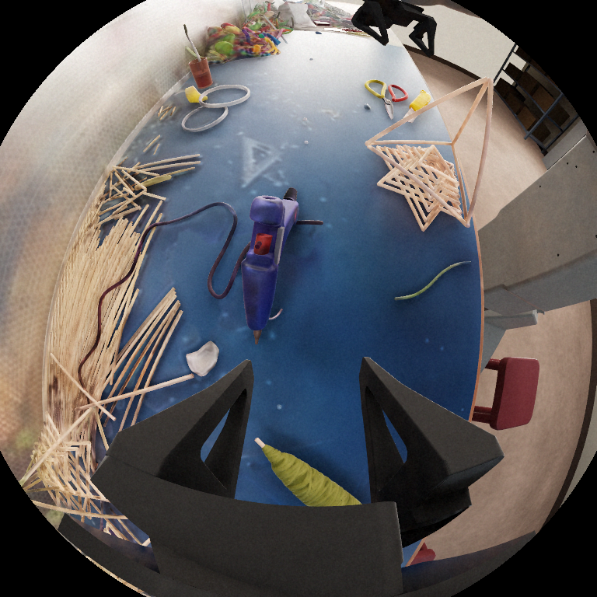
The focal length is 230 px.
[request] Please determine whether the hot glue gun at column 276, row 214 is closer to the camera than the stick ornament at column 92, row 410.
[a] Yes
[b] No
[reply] [a] Yes
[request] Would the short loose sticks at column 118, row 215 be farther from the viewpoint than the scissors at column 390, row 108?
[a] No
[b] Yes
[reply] [a] No
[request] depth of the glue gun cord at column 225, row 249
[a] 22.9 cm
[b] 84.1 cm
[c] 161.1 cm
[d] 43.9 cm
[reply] [a] 22.9 cm
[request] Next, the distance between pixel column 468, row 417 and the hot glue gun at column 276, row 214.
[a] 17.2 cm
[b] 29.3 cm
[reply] [b] 29.3 cm
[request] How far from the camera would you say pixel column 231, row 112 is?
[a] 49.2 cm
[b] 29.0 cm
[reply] [b] 29.0 cm
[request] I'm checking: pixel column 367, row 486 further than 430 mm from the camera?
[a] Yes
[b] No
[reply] [b] No
